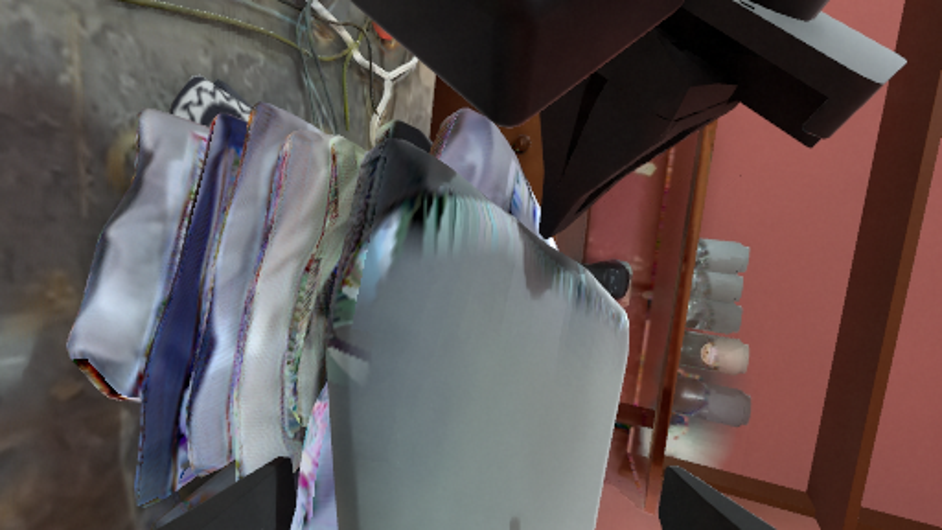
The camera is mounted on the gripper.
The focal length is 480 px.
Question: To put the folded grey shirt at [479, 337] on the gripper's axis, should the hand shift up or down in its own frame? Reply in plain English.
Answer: It's up.

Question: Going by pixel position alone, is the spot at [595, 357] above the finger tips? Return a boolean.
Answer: True.

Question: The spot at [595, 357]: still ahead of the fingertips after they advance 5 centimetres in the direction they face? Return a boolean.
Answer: true

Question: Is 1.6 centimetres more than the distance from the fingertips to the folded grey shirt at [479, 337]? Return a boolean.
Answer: false

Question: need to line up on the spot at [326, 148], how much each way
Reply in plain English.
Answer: I'd say 7.0 centimetres left and 6.3 centimetres up.

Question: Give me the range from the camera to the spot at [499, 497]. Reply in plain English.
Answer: I'd estimate 11.8 centimetres.

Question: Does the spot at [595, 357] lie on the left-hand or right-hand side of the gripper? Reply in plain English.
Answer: The spot at [595, 357]? right.

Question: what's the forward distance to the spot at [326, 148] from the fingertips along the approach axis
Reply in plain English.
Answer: 13.5 centimetres from the fingertips.

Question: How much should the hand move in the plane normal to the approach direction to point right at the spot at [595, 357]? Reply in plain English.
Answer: Move the gripper 5.1 centimetres right and 2.3 centimetres down.

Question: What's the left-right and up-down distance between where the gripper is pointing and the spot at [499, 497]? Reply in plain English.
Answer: Correction is 0.6 centimetres right and 1.0 centimetres down.

